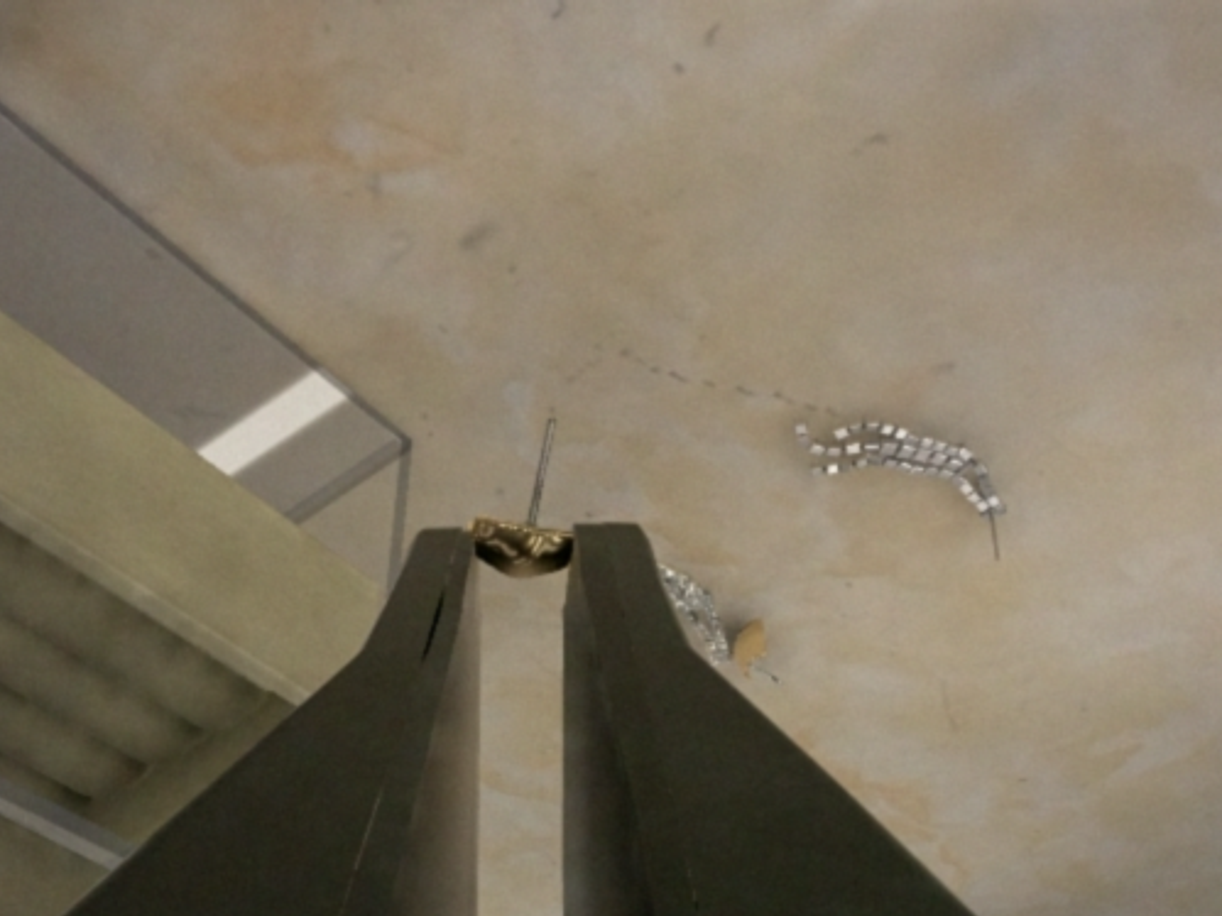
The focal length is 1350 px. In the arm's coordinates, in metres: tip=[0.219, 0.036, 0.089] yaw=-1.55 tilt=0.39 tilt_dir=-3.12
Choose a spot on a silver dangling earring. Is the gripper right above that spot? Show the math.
Silver dangling earring: pixel (936, 459)
Spot straight below the gripper: (525, 146)
Offset right in the image: about 0.076 m
Offset up in the image: about -0.062 m
Image right, in the arm's axes = (cos(yaw), sin(yaw)) = (cos(-1.55), sin(-1.55)) = (0.021, -1.000)
Image up, in the arm's axes = (-sin(yaw), cos(yaw)) = (1.000, 0.021)
Move = offset right * image right + offset up * image up = 0.076 * (0.021, -1.000) + (-0.062) * (1.000, 0.021) = (-0.060, -0.077) m
Target = tip + move = (0.219, 0.036) + (-0.060, -0.077) = (0.159, -0.041) m
Distance to move = sqrt((-0.060)^2 + (-0.077)^2) = 0.098 m
Lined up (within 0.02 m)? 0.098 >= 0.02, so no
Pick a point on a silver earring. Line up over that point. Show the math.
Silver earring: pixel (694, 598)
Spot straight below the gripper: (525, 146)
Offset right in the image: about 0.034 m
Offset up in the image: about -0.100 m
Image right, in the arm's axes = (cos(yaw), sin(yaw)) = (cos(-1.55), sin(-1.55)) = (0.021, -1.000)
Image up, in the arm's axes = (-sin(yaw), cos(yaw)) = (1.000, 0.021)
Move = offset right * image right + offset up * image up = 0.034 * (0.021, -1.000) + (-0.100) * (1.000, 0.021) = (-0.099, -0.036) m
Target = tip + move = (0.219, 0.036) + (-0.099, -0.036) = (0.120, 0.000) m
Distance to move = sqrt((-0.099)^2 + (-0.036)^2) = 0.105 m
Lined up to begin with (within 0.02 m)? 0.105 >= 0.02, so no
